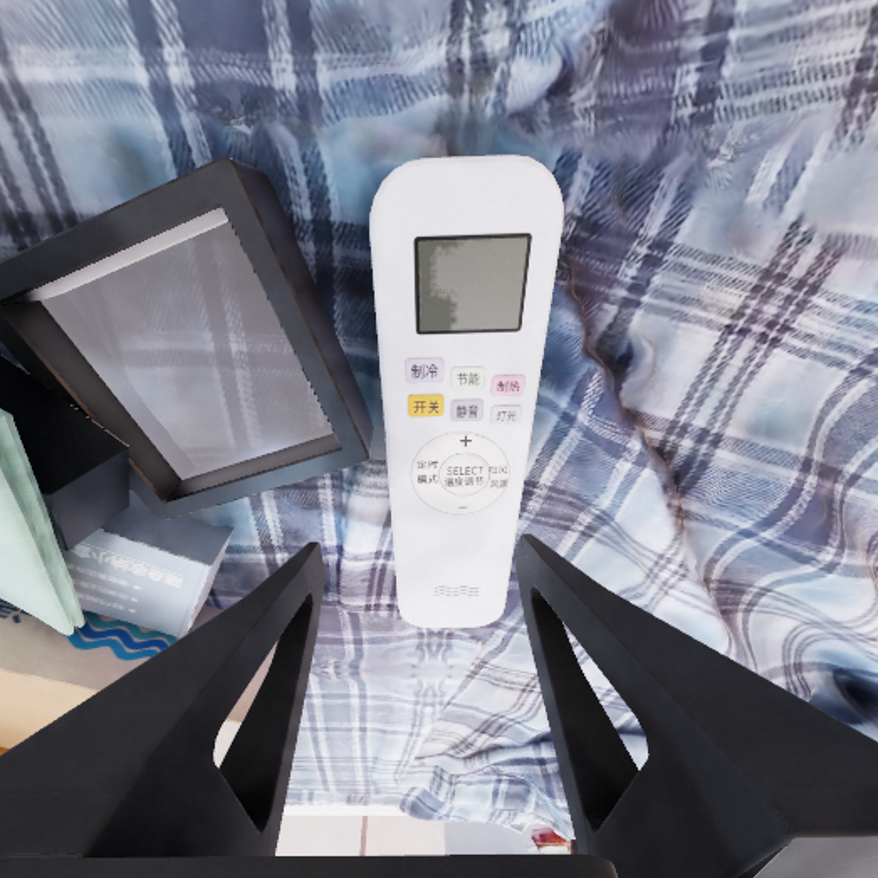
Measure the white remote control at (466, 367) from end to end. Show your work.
Actual size ≈ 14.5 cm
Edges: (466, 156), (466, 627)
Size in the image = 627 - 156 = 471 px
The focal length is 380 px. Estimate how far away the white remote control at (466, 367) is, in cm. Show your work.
Depth = focal length · actual size / size in the image = 380 · 14.5 / 471 = 11.7 cm
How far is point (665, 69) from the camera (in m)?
0.08
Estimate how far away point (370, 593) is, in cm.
16.3
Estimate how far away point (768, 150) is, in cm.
8.5
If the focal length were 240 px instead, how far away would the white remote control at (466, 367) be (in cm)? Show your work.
Depth = focal length · actual size / size in the image = 240 · 14.5 / 471 = 7.4 cm
